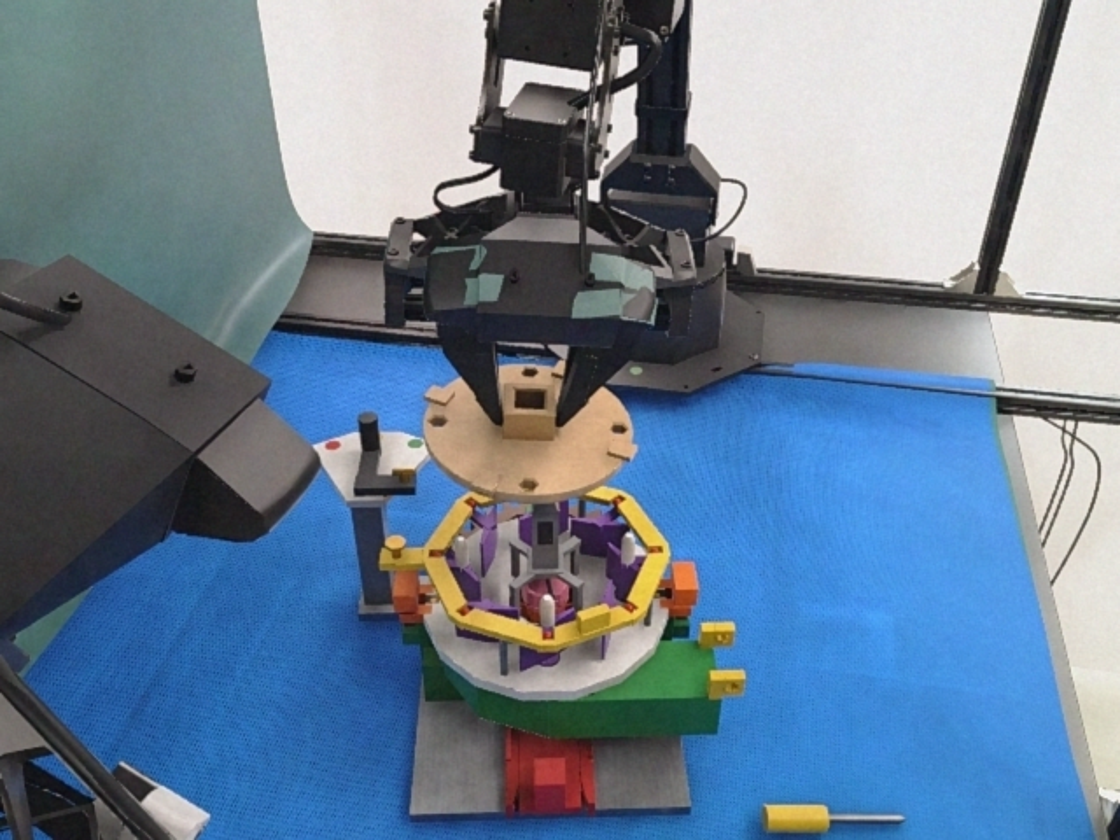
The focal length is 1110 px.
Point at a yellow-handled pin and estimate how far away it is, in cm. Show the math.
Position in the image: (777, 823)
Edge pixels: (761, 819), (904, 819)
Size in pixels = 904 − 761 = 143 px
True size ≈ 8.5 cm
Distance from the camera = focal length × true size ÷ size in pixels = 1110 × 8.5 ÷ 143 = 66.0 cm
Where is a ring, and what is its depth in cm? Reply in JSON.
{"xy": [520, 636], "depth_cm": 61.4}
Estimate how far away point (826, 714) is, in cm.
70.9
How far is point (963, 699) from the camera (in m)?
0.719
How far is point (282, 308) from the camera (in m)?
1.076
